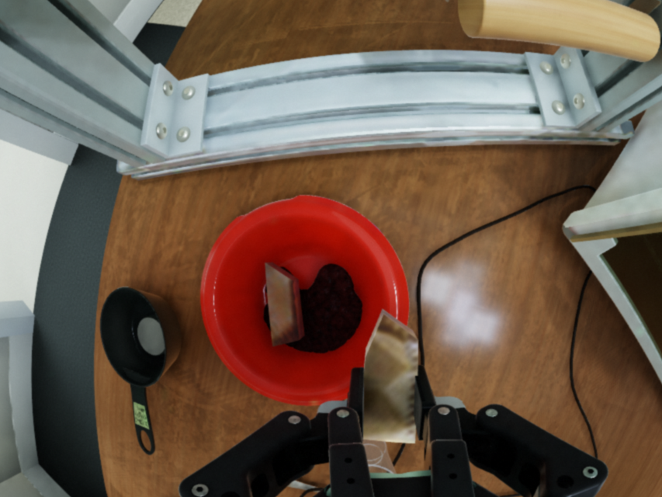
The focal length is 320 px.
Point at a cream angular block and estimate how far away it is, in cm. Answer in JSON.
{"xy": [386, 376], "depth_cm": 14.3}
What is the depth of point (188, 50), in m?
0.284
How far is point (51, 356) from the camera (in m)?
0.954
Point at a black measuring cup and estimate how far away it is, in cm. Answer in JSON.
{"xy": [123, 306], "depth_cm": 23.4}
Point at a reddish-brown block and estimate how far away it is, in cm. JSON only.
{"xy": [283, 333], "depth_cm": 22.3}
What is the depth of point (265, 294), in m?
0.248
